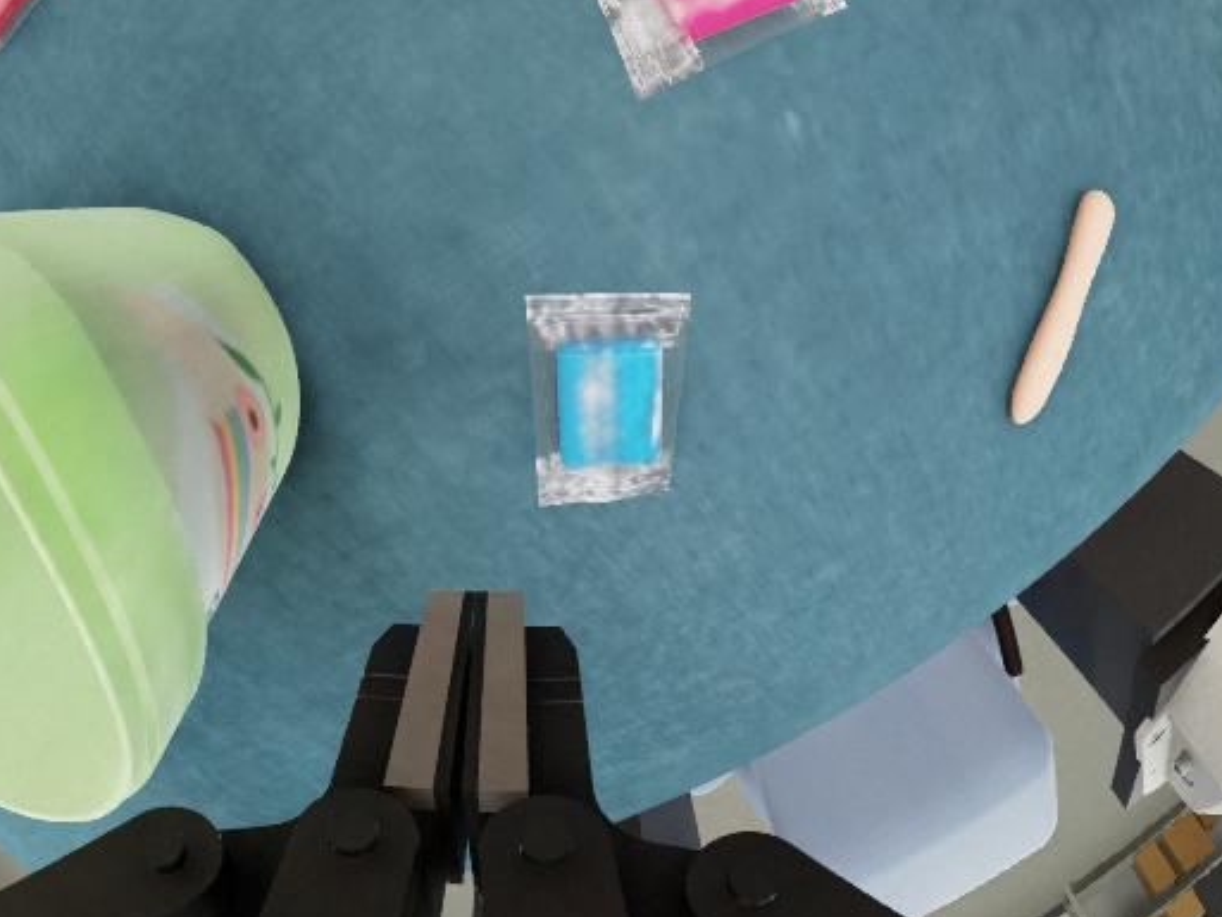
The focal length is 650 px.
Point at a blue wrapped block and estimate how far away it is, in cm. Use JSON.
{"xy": [622, 377], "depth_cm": 17.8}
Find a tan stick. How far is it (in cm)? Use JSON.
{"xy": [1096, 234], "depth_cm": 15.7}
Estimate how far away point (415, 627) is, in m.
0.09
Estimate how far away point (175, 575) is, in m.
0.10
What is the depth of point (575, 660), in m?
0.08
